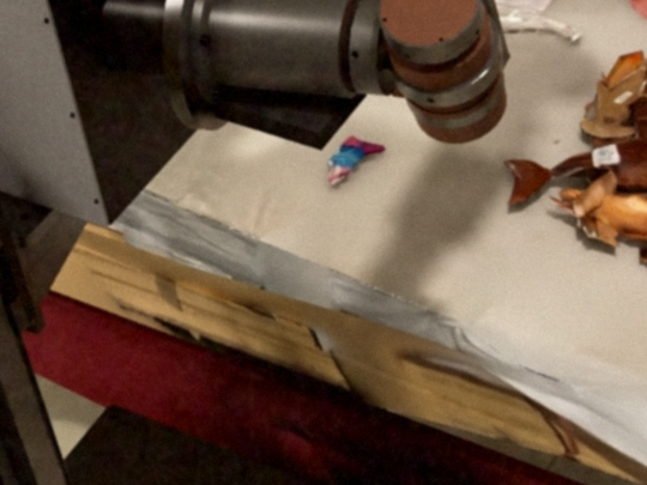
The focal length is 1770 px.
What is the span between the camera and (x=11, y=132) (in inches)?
63.63

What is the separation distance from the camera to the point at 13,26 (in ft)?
4.937

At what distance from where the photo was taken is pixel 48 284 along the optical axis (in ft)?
5.648

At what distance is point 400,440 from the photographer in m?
2.274

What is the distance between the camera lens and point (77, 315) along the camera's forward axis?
2500mm

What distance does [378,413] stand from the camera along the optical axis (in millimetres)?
2278

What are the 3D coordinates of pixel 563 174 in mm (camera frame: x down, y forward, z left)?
(-78, 2018, -276)

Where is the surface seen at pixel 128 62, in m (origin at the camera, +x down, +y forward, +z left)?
(-0.157, 1.543, 0.170)

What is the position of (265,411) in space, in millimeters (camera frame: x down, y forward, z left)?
(228, 2405, 78)

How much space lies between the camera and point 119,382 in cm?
256.8

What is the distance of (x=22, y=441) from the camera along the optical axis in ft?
5.756

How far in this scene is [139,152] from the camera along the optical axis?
1648mm
